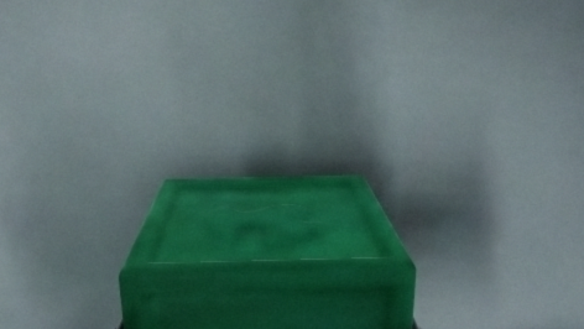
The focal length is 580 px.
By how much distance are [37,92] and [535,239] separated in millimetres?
155

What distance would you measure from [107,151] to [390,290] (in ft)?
0.33

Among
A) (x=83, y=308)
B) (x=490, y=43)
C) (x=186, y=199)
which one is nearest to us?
(x=186, y=199)

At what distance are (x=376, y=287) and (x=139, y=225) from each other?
94 millimetres

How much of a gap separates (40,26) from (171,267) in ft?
0.30

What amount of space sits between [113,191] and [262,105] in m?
0.05

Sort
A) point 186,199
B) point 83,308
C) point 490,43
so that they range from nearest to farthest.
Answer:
point 186,199 → point 490,43 → point 83,308

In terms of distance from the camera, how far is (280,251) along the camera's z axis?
11.3 cm

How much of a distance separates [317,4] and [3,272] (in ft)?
0.42

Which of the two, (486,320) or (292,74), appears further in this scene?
(486,320)

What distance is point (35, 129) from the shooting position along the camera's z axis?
165 mm

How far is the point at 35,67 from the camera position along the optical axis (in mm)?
160

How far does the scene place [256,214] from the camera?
13.0cm

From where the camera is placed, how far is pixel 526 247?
0.18 metres

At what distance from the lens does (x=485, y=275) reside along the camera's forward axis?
18.4 centimetres

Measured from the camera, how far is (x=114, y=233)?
0.577 ft

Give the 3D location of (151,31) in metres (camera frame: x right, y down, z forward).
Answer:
(-0.039, -0.037, 0.158)

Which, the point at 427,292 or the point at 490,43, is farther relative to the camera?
the point at 427,292

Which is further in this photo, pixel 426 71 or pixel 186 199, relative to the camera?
pixel 426 71

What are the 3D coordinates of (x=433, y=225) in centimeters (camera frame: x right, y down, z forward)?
(4.3, 1.9, 17.8)

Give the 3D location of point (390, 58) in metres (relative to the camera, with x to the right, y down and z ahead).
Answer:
(0.027, -0.030, 0.163)

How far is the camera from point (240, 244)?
0.12 metres

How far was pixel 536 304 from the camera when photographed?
0.615ft
